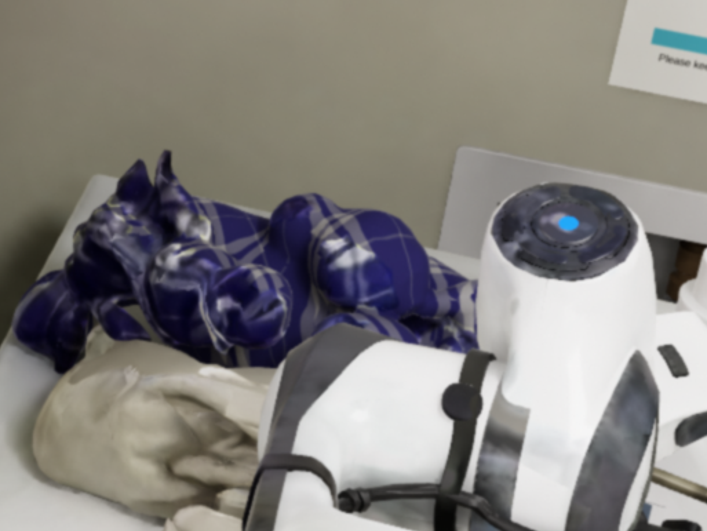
Distance of the spot at (51,91) from the lens? [metres] A rough figure will do. Answer: about 2.7m
How far does the spot at (491,36) lie from the point of view of this shot? [metres] A rough figure will do. Answer: about 2.6m
closer one? the spot at (94,414) / the spot at (306,26) Answer: the spot at (94,414)
What's the depth to the spot at (430,88)? [metres] A rough figure will do. Answer: about 2.7m
Camera distance of the spot at (700,222)? [metres] A rough figure will do. Answer: about 2.7m
is the spot at (24,334) further away than 1m from cam Answer: yes
Distance, the spot at (94,414) to the spot at (700,222)? [metres] A rough figure will do. Answer: about 0.7m
